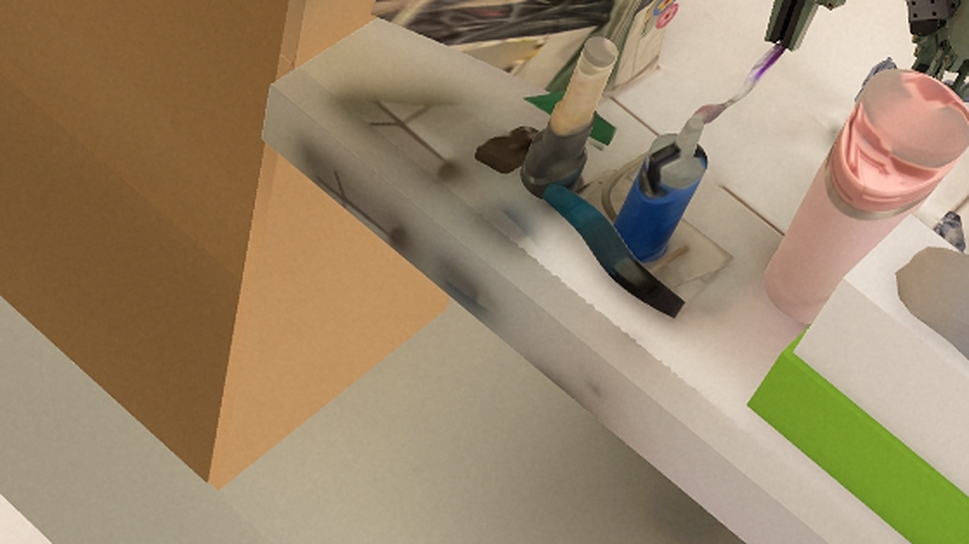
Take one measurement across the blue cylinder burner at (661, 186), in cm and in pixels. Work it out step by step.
Real size ≈ 4.8 cm
Edges: (638, 175), (689, 200)
Size in pixels = √((689 − 638)² + (200 − 175)²) = 57 px
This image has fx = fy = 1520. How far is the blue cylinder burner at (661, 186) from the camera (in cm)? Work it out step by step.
Depth = focal length × real size / size in pixels = 1520 × 4.8 / 57 = 128.0 cm
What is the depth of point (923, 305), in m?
1.102
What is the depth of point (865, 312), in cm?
112.8
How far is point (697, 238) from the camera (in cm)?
134.5
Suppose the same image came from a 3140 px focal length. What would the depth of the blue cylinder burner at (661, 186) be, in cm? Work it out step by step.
Depth = focal length × real size / size in pixels = 3140 × 4.8 / 57 = 264.4 cm
